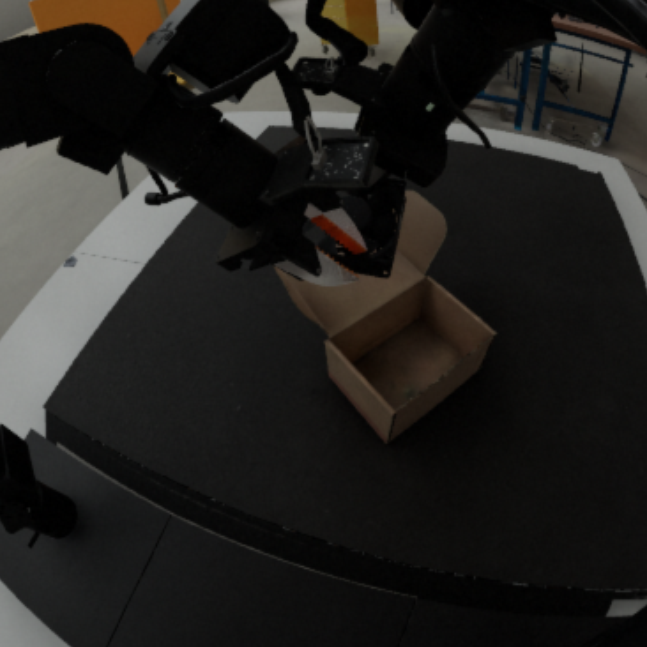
What is the true 3D distance from the point at (532, 154) to the point at (83, 52)?
110.6 centimeters.
Give the depth of the point at (73, 30) relative to the camera.
11.9 centimeters.
From the camera, how far is the point at (532, 154)?
91.4 centimeters.
distance camera the point at (170, 50)
16.3 centimeters.
What is the Euclidean distance between the point at (73, 30) and the point at (170, 50)?
5.7 centimeters.
